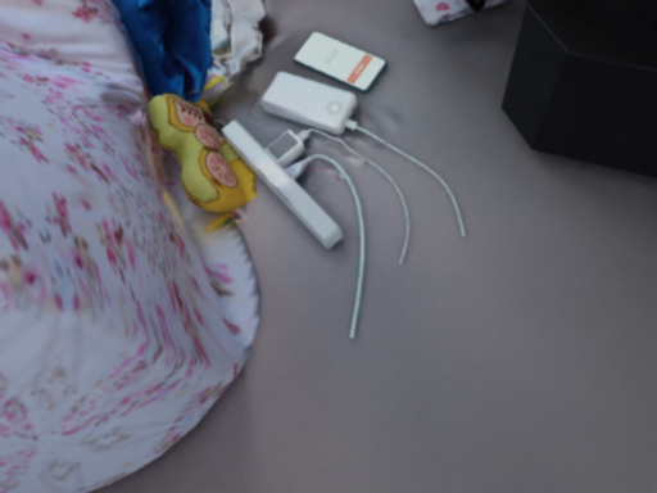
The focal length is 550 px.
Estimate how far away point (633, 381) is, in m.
0.707
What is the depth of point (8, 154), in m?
0.557
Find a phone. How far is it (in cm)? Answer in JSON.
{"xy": [334, 57], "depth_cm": 95.8}
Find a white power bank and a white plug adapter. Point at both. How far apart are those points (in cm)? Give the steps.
White power bank: pixel (334, 104), depth ≈ 89.8 cm
White plug adapter: pixel (285, 154), depth ≈ 87.6 cm
Offset across the image ≈ 11.5 cm
Depth offset = 89.8 - 87.6 = 2.2 cm
Total distance = √(offset across the image² + depth offset²) = √(11.5² + 2.2²) = 11.7 cm
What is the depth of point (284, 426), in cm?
74.9
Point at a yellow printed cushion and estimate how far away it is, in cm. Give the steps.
Location: (180, 125)
Edge pixels: (159, 95), (236, 207)
Apparent span = √((236 - 159)² + (207 - 95)²) = 136 px
Physical span ≈ 21.3 cm
Distance = focal length × physical span / apparent span = 550 × 21.3 / 136 = 86.1 cm
